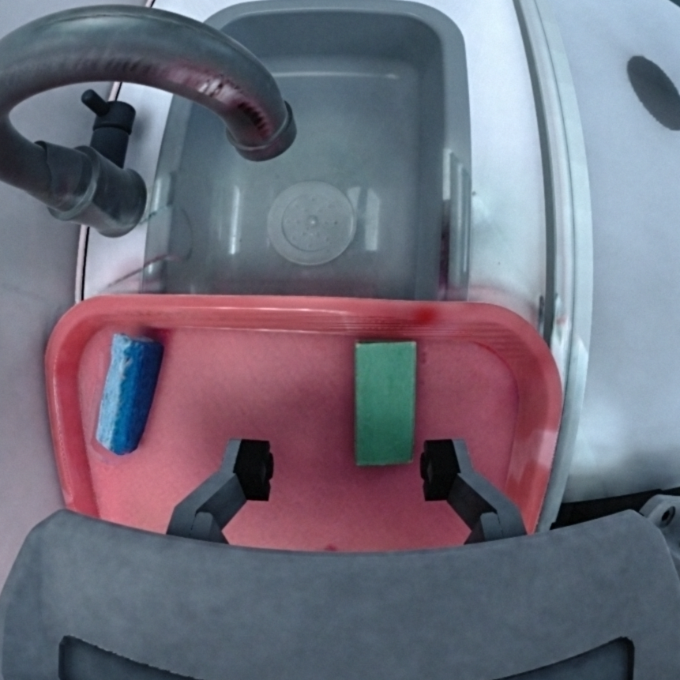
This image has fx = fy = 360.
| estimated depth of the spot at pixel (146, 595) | 6.6 cm |
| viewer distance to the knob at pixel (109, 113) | 14.6 cm |
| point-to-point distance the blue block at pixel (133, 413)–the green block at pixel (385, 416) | 13.3 cm |
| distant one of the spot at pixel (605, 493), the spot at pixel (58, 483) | the spot at pixel (605, 493) |
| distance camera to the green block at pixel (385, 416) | 17.1 cm |
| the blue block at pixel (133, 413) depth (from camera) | 16.9 cm |
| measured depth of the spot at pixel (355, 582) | 7.3 cm |
